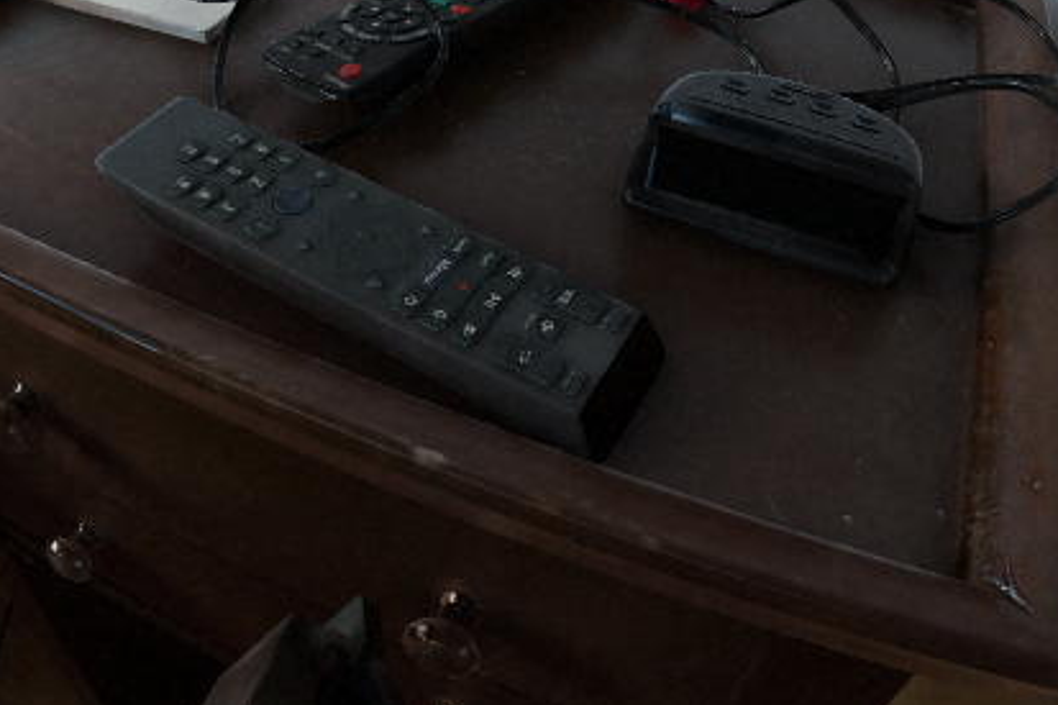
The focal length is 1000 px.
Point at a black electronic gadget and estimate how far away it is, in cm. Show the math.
Pixel: (774, 152)
Endpoints: (645, 125), (919, 209)
Size in pixels = √((919 - 645)² + (209 - 125)²) = 287 px
True size ≈ 9.1 cm
Distance from the camera = focal length × true size / size in pixels = 1000 × 9.1 / 287 = 31.7 cm
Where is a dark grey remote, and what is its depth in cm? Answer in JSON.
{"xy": [549, 329], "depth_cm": 26.4}
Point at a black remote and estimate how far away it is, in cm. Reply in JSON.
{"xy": [385, 34], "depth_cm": 37.3}
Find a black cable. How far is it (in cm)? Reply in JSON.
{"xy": [897, 91], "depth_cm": 35.3}
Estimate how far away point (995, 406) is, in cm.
25.0
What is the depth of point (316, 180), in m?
0.300
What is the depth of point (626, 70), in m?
0.408
